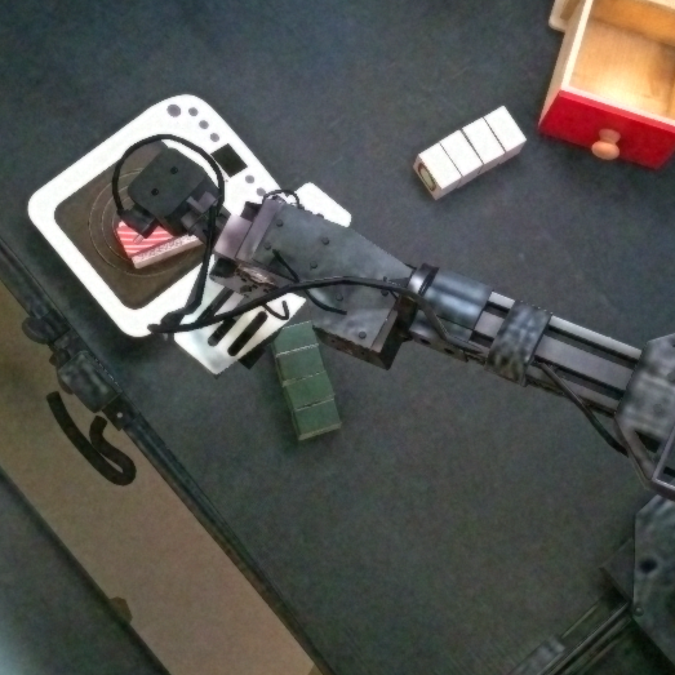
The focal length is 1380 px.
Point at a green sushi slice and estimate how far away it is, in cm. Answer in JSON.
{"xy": [296, 368], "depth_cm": 114.0}
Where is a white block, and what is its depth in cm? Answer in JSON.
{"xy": [439, 177], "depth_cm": 118.5}
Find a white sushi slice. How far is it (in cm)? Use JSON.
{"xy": [479, 130], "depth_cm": 119.8}
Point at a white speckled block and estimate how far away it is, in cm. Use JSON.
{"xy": [158, 252], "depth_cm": 112.9}
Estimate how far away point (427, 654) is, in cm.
114.2
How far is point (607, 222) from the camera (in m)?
1.233
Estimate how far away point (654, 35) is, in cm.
125.1
